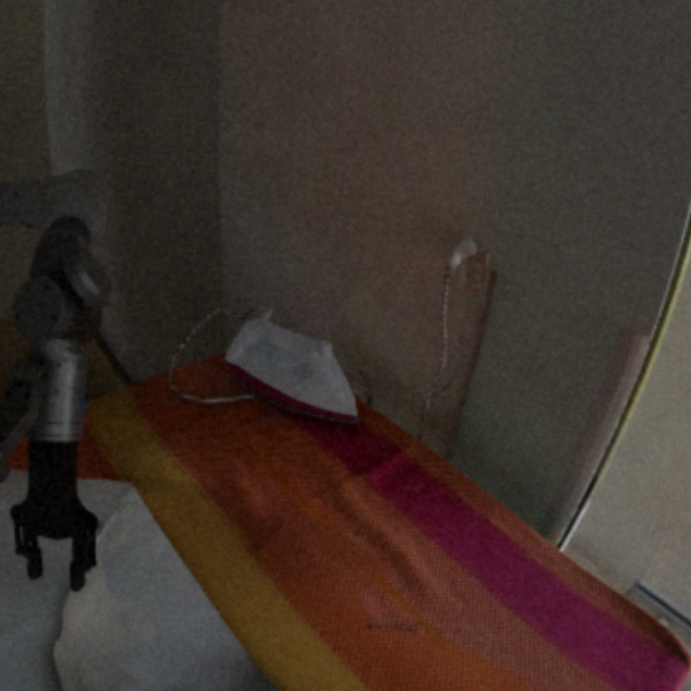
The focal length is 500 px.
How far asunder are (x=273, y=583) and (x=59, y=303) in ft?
1.135

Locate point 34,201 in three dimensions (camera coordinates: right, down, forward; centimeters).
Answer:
(-47.1, -22.6, 63.4)

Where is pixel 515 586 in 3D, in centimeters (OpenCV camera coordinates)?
(19.0, 26.3, 48.2)

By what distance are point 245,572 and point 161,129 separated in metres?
1.175

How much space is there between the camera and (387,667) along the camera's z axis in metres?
0.396

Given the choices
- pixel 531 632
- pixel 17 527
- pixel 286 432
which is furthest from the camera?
pixel 286 432

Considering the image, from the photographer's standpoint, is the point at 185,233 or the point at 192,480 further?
the point at 185,233

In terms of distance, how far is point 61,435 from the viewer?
1.259 feet

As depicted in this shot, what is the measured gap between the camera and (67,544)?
1.550ft

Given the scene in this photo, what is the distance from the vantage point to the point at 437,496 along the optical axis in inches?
23.70

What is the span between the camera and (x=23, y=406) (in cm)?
34.3

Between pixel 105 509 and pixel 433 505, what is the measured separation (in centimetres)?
40.3

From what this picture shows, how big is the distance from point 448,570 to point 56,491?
413 mm

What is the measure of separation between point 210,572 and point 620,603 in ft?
1.518

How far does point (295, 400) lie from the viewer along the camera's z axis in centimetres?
72.1

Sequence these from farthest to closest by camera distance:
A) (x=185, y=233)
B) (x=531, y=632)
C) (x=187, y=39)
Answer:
(x=185, y=233) → (x=187, y=39) → (x=531, y=632)

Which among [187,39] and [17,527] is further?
[187,39]

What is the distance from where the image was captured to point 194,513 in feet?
1.792

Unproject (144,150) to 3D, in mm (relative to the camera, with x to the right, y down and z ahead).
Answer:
(-600, -598, 1341)

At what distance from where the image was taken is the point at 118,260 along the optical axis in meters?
1.871

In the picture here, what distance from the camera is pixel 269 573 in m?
0.483

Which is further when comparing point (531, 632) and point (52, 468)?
point (531, 632)

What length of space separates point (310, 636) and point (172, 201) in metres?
1.169
